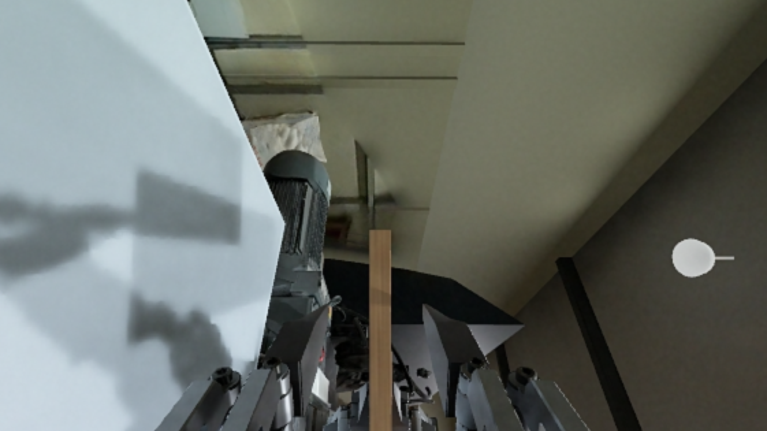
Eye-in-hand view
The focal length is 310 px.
How far must the fingertips go to be at pixel [383, 233] (cm)? Tell me briefly.

Something like 4.1 cm.

What is the lateral distance, with direction, from the gripper tips to the tan board located at [378, 249] (cm)? Answer in a sentence.

It's 0.1 cm right.

Report the tan board located at [378, 249]'s offset above or below the gripper's aim line in the gripper's own frame. Use cm. Tell me briefly.

Target offset 2.9 cm up.

For alignment with pixel [394, 416], is a rightward move of the end effector required?

yep

Please report the left/right offset of pixel [354, 394] from the gripper. Use cm. Tell me briefly.

Just about 1.4 cm left.

